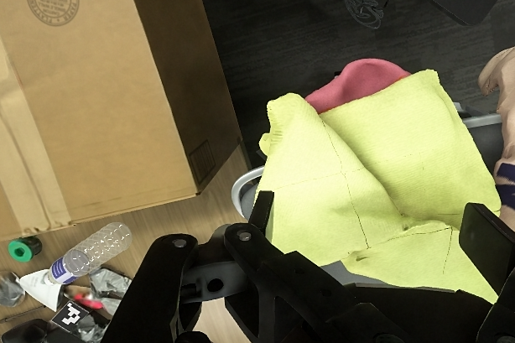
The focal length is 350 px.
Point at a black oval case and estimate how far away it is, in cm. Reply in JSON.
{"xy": [24, 330], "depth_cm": 73.9}
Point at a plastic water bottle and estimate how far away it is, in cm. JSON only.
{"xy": [106, 247], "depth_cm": 64.8}
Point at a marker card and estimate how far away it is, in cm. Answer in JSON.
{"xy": [70, 311], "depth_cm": 72.9}
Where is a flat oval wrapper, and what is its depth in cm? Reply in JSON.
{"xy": [9, 286], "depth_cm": 74.2}
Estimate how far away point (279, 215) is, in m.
0.239
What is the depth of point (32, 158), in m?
0.386
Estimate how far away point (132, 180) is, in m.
0.390
